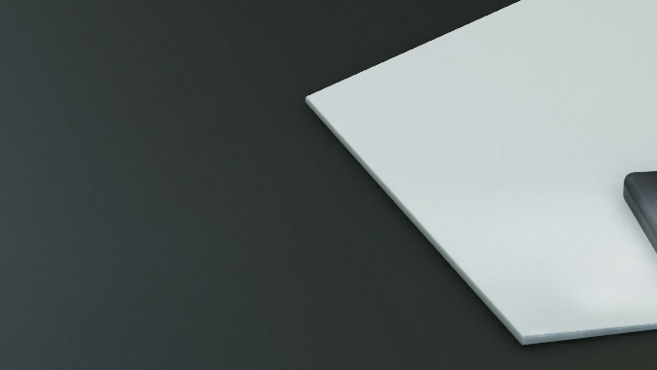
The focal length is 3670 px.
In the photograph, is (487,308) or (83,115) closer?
(487,308)

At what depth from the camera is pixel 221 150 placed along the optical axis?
1244mm

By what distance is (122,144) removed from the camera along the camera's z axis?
1.247 m

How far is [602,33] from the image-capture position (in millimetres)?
1285

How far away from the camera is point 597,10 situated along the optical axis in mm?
1296

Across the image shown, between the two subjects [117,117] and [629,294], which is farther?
[117,117]

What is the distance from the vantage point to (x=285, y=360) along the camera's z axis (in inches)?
45.85

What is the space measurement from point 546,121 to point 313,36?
95mm

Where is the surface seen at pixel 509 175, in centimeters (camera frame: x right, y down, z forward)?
(6.0, -0.3, 122.6)

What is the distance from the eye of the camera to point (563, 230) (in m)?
1.204

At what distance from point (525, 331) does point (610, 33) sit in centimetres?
15.9

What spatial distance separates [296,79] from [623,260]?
14.6 cm

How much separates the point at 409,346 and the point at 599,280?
67 millimetres

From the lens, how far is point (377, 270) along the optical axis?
119.6 centimetres

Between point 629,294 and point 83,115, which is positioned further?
point 83,115

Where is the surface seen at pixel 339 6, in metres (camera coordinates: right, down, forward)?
(0.004, -0.063, 1.303)

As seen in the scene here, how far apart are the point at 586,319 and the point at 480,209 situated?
6.3 cm

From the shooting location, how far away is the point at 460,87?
1.263 m

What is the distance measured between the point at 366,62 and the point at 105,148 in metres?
0.100

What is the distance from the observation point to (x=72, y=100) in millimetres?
1265

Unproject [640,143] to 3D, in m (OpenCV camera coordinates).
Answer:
(0.105, -0.014, 1.239)
